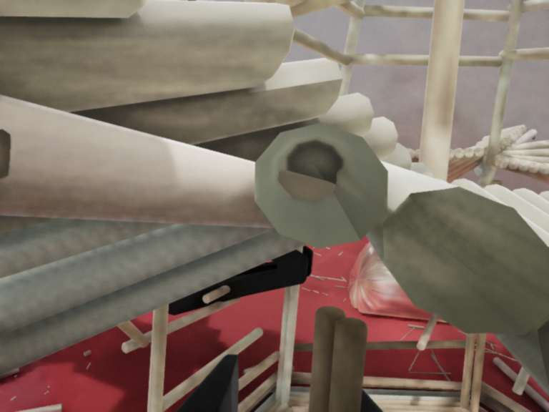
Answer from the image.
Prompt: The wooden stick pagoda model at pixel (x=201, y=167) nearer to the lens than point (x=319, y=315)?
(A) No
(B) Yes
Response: (B) Yes

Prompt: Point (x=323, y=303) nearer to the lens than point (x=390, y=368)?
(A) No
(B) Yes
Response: (A) No

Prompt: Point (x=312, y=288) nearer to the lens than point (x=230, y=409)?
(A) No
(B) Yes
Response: (A) No

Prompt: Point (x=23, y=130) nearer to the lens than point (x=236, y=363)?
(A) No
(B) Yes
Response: (B) Yes

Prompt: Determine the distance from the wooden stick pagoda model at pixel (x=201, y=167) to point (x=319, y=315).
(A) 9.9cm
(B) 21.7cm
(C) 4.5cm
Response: (C) 4.5cm

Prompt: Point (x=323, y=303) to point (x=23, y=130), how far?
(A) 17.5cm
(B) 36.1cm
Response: (B) 36.1cm

